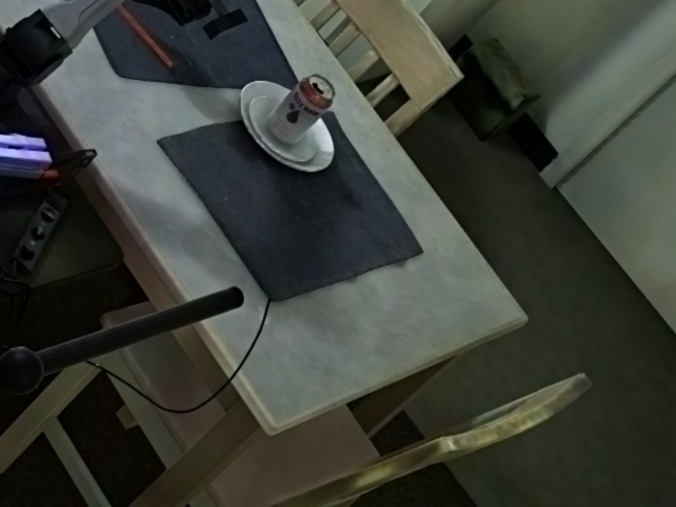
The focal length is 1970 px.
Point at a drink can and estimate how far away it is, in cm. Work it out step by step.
Pixel: (300, 114)
Edges: (275, 137), (327, 80)
Apparent size = √((327 - 275)² + (137 - 80)²) = 77 px
Physical size ≈ 13.1 cm
Depth = focal length · physical size / apparent size = 1970 · 13.1 / 77 = 335.2 cm
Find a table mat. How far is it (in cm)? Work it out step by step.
Pixel: (287, 212)
Edges: (240, 120), (345, 280)
Apparent size = √((345 - 240)² + (280 - 120)²) = 191 px
Physical size ≈ 33.1 cm
Depth = focal length · physical size / apparent size = 1970 · 33.1 / 191 = 341.4 cm
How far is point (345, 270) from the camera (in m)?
3.229
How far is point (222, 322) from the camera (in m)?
2.963
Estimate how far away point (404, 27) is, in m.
3.672
